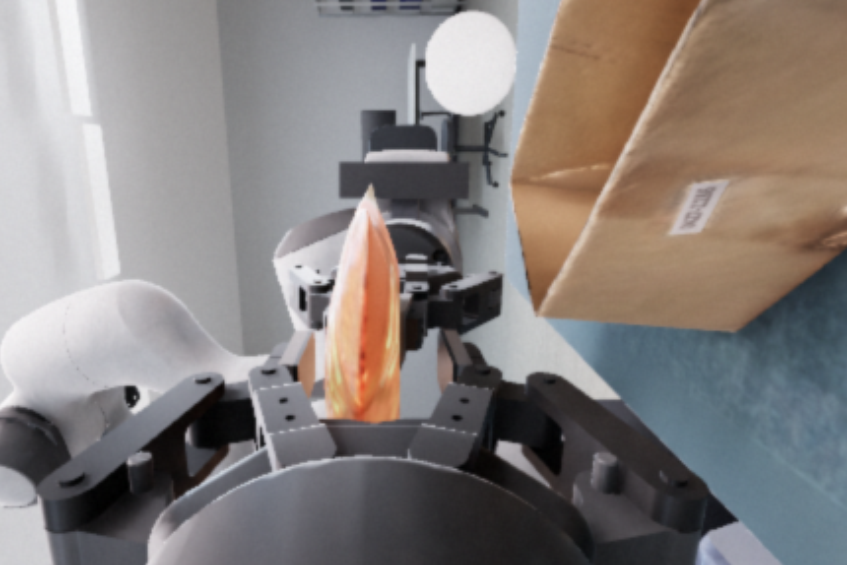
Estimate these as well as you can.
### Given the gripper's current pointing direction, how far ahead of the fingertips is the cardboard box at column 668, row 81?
2.1 centimeters

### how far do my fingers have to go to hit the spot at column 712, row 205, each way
16.8 centimeters right; 5.3 centimeters up; 6.6 centimeters forward

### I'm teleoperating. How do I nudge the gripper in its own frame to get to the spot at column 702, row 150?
14.4 centimeters right; 8.0 centimeters up; 4.2 centimeters forward

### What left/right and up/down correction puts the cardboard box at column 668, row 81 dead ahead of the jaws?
11.3 centimeters right; 10.5 centimeters up

